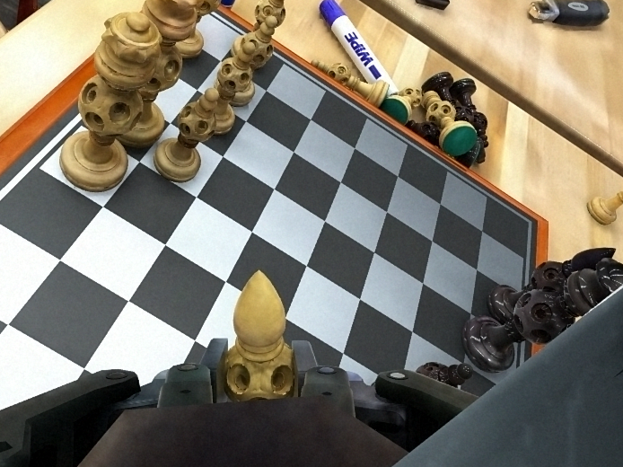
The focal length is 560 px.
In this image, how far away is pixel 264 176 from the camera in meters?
0.362

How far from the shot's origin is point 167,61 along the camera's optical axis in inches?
11.08

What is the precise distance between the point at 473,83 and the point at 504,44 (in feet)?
0.587

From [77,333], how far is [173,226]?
8.0 centimetres

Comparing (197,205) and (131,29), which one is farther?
(197,205)

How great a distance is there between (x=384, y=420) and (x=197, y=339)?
0.158 meters

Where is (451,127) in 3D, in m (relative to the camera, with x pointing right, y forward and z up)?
(0.114, 0.463, 0.088)

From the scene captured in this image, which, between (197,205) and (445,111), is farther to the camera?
(445,111)

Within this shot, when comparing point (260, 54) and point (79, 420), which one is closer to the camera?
point (79, 420)

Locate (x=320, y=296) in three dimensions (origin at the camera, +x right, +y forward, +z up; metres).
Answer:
(0.005, 0.336, -0.038)

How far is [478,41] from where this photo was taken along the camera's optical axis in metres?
0.648

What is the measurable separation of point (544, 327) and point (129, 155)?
0.256 m

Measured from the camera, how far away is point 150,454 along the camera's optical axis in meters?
0.055

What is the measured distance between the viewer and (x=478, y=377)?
365 mm

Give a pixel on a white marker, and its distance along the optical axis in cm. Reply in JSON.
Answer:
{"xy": [355, 48], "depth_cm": 49.9}

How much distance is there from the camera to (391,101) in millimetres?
468

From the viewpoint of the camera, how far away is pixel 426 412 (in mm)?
139

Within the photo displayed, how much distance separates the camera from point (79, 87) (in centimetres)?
32.7
